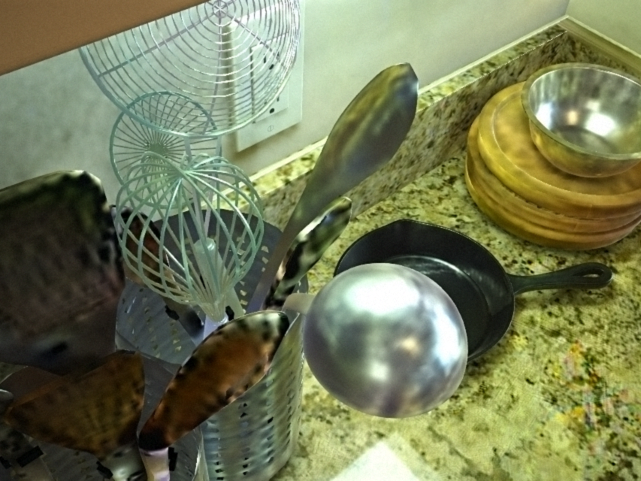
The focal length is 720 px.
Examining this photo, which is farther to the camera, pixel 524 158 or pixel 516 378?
pixel 524 158

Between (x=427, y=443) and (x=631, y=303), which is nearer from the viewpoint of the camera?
(x=427, y=443)

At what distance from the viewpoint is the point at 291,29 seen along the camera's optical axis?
0.430 meters

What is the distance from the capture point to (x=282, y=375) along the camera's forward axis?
441 mm

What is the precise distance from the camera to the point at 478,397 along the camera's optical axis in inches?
23.26

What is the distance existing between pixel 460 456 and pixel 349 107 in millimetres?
304

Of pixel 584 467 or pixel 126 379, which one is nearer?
pixel 126 379

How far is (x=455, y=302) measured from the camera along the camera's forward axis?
0.650m

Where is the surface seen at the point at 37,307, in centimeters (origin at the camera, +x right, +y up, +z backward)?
(-13.1, -3.1, -33.9)

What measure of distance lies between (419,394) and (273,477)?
23.5 cm

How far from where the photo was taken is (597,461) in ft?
1.829

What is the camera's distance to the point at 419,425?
22.54 inches

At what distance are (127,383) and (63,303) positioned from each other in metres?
0.049

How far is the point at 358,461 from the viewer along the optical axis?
551 mm

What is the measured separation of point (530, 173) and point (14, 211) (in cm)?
48.8

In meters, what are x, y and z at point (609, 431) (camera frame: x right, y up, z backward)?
(0.233, -0.154, -0.575)

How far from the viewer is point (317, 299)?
1.219ft
